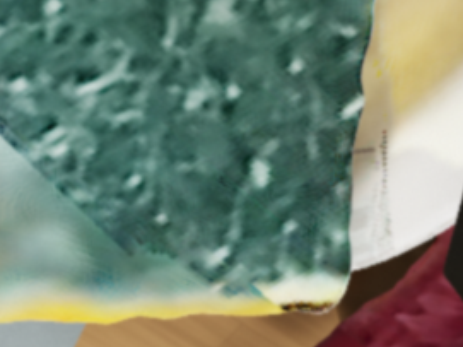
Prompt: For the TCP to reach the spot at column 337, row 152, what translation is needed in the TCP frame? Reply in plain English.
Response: 0.029 meters to the right, 0.000 meters up and 0.015 meters forward in the hand's frame.

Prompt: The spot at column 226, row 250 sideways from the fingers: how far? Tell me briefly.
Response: 0.011 meters to the right, roughly.

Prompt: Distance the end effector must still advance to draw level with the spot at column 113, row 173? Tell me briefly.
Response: 0.010 meters or so.

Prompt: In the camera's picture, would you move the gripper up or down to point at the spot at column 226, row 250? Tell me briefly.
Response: Needs to go down.

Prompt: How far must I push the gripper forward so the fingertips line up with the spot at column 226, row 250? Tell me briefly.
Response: About 0.008 meters.

